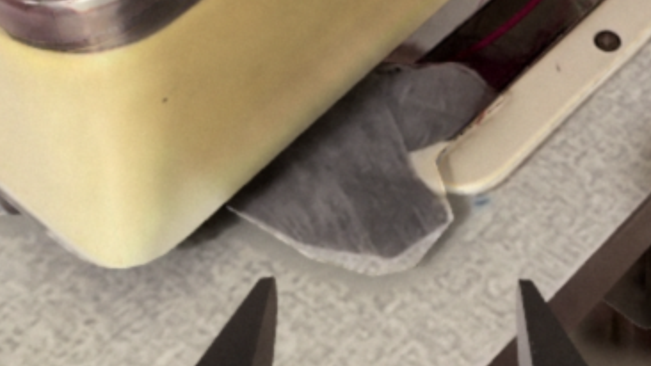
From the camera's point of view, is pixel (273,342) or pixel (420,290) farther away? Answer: pixel (420,290)
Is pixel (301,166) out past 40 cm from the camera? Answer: no
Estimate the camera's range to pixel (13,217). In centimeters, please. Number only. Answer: 25.8
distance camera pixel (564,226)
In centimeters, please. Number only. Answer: 25.2
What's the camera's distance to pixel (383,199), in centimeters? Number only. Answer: 24.9
